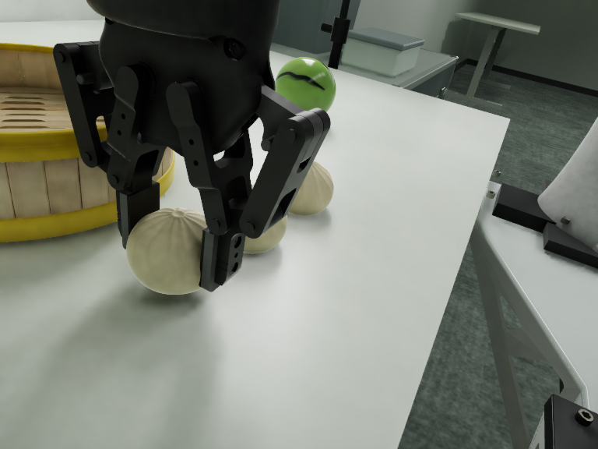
- Now determine: the spot at 193,244 or the spot at 490,169, which is farther from the camera? Answer in a sentence.
- From the camera's viewpoint, the farther of the spot at 193,244 and the spot at 490,169 is the spot at 490,169.
- depth of the spot at 195,98
Answer in a sentence.
- Seen from the camera, the spot at 195,98 lies at a depth of 175 millimetres.
- Find the distance between the spot at 148,290 and the spot at 446,129. Answer in a sentence.
- A straight line from the spot at 148,290 to the spot at 446,129 would be 520 millimetres long.
- Estimate the distance that separates the spot at 490,169 and the spot at 193,244. Answer in a sentence.
- The segment joining the spot at 490,169 and the spot at 193,244 has a length of 416 millimetres.
